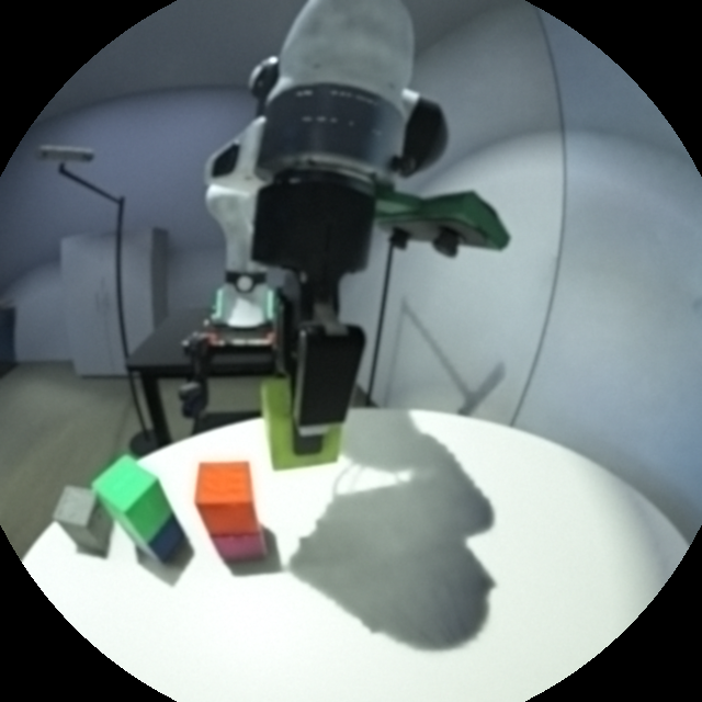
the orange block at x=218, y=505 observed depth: 17.5 cm
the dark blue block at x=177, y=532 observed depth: 19.9 cm
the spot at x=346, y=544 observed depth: 25.1 cm
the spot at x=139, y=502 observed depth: 15.2 cm
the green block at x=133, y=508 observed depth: 14.3 cm
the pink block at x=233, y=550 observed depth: 20.1 cm
